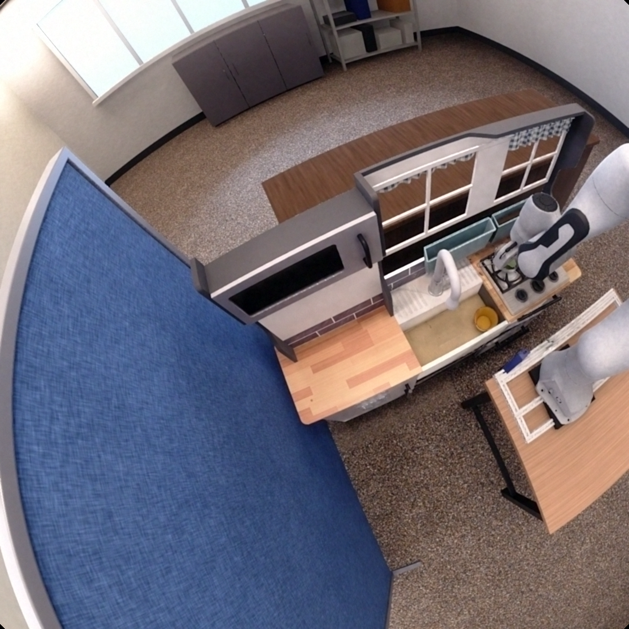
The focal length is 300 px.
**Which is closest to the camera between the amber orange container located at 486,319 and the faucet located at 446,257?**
the faucet

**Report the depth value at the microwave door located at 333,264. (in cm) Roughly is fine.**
about 58 centimetres

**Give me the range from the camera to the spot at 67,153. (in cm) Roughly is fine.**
about 34 centimetres

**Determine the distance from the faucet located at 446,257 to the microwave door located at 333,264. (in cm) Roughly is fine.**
about 31 centimetres

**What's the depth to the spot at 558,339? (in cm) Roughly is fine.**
about 73 centimetres

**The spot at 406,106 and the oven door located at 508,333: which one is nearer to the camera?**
the oven door located at 508,333

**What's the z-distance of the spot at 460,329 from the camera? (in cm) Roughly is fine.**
about 94 centimetres

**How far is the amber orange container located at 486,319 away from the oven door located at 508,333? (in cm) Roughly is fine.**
about 34 centimetres

